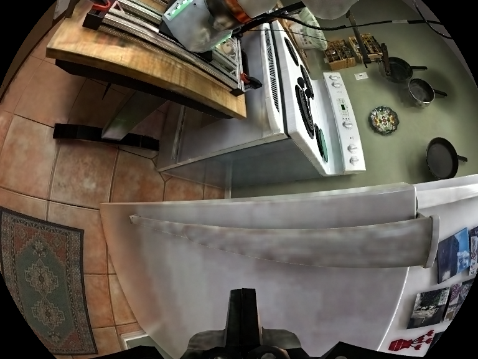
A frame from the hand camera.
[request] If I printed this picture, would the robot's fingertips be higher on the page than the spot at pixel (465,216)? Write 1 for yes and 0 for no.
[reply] 0
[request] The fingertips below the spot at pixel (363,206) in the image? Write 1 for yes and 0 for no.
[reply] 1
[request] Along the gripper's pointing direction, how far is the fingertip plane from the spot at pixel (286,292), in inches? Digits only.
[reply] 3.7
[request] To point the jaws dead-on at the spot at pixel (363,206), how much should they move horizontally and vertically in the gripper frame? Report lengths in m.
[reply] right 0.101; up 0.040
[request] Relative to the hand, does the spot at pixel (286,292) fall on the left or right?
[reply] right
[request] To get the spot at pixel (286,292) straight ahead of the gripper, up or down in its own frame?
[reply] down
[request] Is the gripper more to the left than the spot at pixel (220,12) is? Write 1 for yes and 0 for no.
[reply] 0
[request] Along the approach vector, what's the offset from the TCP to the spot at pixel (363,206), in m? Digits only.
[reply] 0.047
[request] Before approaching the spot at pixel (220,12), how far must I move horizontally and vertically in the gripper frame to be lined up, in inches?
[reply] left 1.6; up 15.8
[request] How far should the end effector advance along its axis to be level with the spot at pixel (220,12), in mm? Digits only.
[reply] 154
